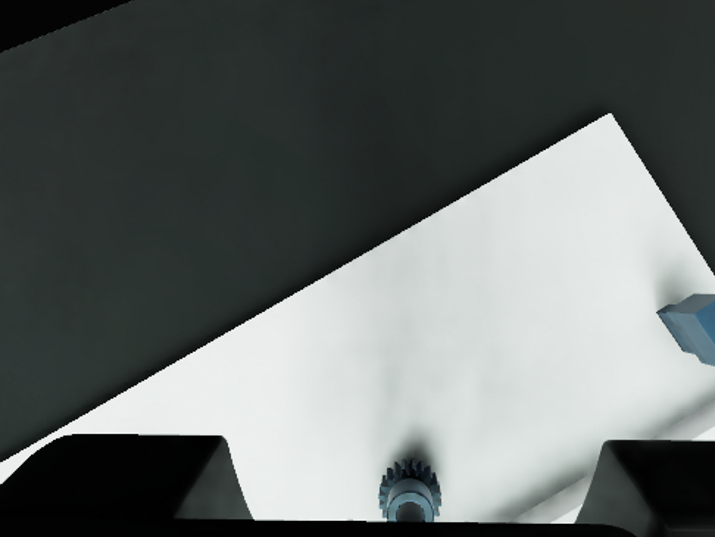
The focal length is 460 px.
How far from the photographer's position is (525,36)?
18.2 cm

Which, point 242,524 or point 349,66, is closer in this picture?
point 242,524

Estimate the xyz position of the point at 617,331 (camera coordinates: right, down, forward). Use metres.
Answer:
(0.097, 0.024, 0.167)

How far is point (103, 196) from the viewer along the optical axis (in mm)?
198

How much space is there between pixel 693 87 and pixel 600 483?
0.631 ft

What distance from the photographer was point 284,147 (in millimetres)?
191

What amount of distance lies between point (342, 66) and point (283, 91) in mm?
26

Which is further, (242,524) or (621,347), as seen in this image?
(621,347)

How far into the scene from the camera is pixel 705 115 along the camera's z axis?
0.569 ft

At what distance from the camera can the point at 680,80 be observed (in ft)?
0.57

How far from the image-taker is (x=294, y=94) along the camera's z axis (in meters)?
0.19

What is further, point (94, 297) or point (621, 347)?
point (94, 297)

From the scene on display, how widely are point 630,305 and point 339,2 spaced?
0.17 metres

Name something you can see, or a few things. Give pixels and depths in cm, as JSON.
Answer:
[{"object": "small blue gear", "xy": [408, 493], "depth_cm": 15.3}]

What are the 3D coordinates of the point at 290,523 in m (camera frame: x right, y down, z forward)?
(-0.005, 0.021, 0.039)

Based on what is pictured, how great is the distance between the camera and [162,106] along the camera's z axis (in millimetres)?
198

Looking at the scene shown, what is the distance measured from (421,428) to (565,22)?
0.17 meters

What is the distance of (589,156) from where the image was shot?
17.1 centimetres
